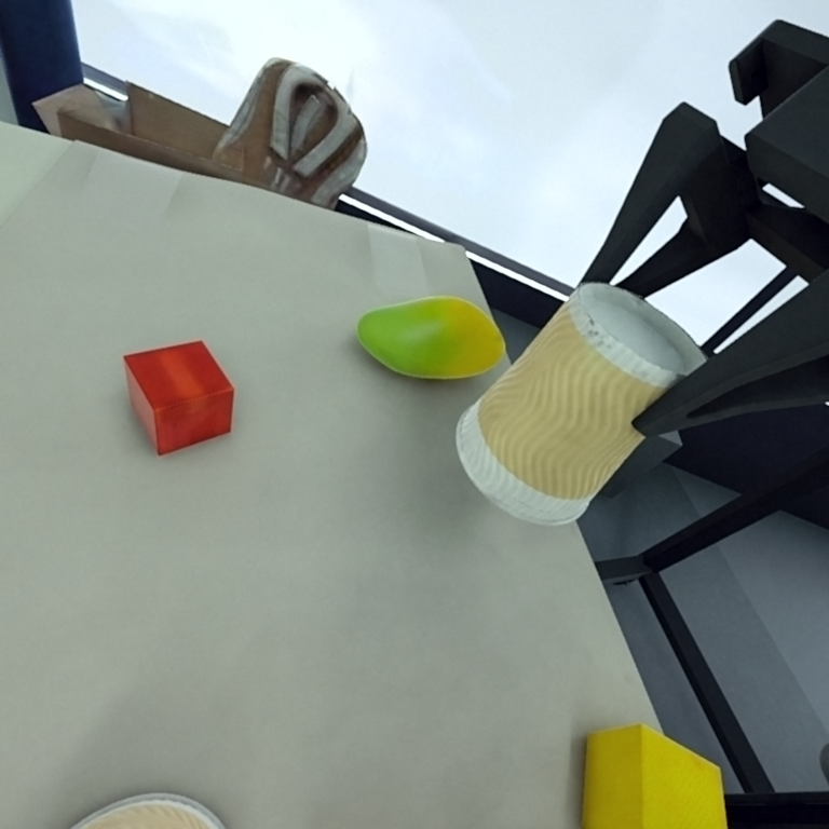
* **width across the red block at pixel [160, 394]:** 6 cm
* **the yellow green mango at pixel [411, 333] width, estimated:** 6 cm
* **lens-to-yellow green mango at pixel [411, 333] distance:** 31 cm
* **camera proximity the red block at pixel [160, 394] vs the paper cup at pixel [549, 419]:** the paper cup
* **longest side of the yellow green mango at pixel [411, 333]:** 11 cm
